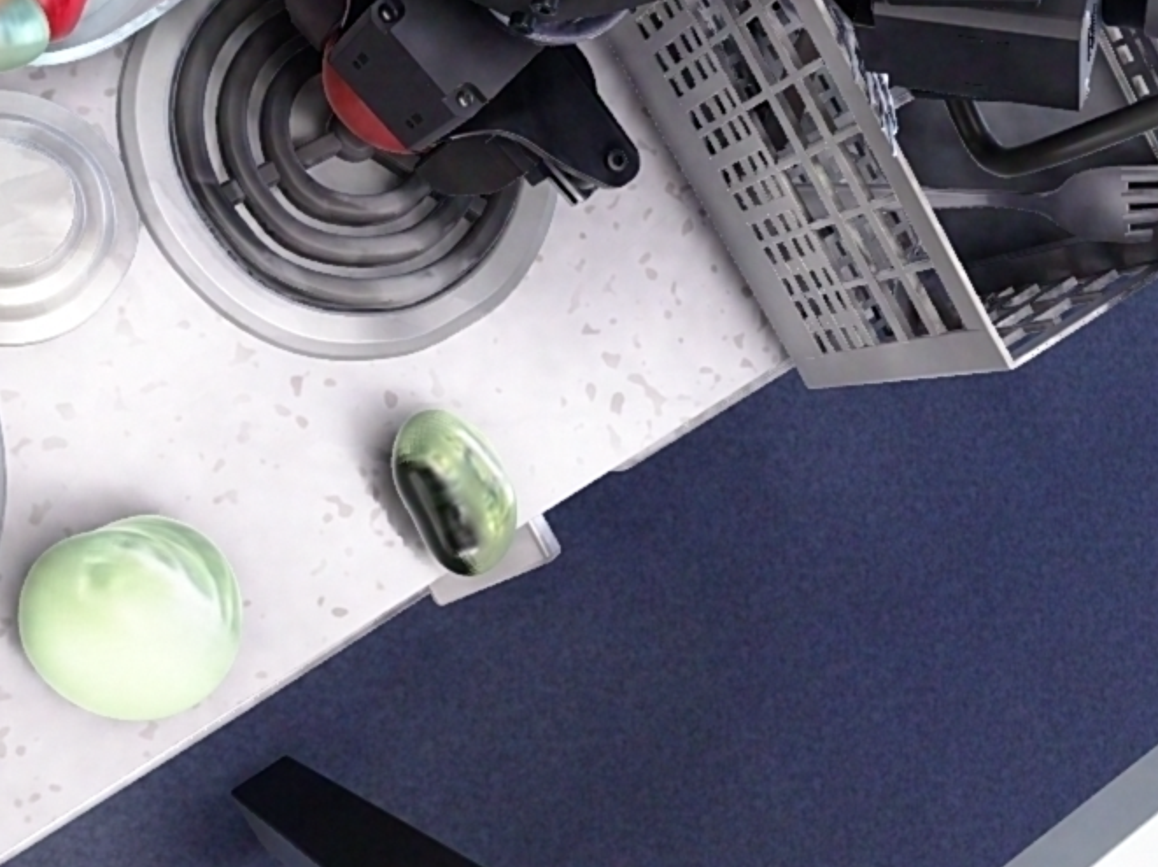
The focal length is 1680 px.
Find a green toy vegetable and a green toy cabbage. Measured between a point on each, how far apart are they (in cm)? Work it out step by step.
Green toy vegetable: at (435, 449), depth ≈ 43.1 cm
Green toy cabbage: at (151, 626), depth ≈ 38.8 cm
Gap across the image ≈ 7.4 cm
Depth gap = 43.1 - 38.8 = 4.3 cm
Straight-line distance = √(gap across the image² + depth gap²) = √(7.4² + 4.3²) = 8.6 cm
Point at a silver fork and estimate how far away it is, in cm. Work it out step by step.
Pixel: (1097, 218)
Edges: (1121, 166), (1125, 243)
Span in pixels = √((1125 - 1121)² + (243 - 166)²) = 77 px
Actual span ≈ 2.1 cm
Depth = focal length · actual span / span in pixels = 1680 · 2.1 / 77 = 45.8 cm
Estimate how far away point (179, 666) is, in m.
0.396
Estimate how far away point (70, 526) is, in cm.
43.5
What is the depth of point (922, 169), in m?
0.516
